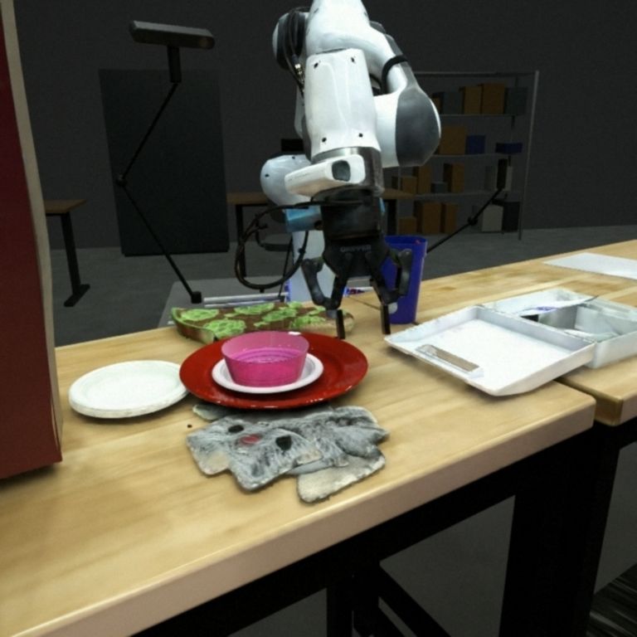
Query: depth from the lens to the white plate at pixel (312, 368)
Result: about 76.8 centimetres
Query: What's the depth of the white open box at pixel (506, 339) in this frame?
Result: about 87.2 centimetres
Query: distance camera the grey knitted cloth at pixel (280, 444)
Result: about 59.3 centimetres
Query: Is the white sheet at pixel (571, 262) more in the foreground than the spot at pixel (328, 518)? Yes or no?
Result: no
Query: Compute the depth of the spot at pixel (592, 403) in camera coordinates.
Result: about 70.0 centimetres
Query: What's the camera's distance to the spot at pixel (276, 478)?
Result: about 54.8 centimetres
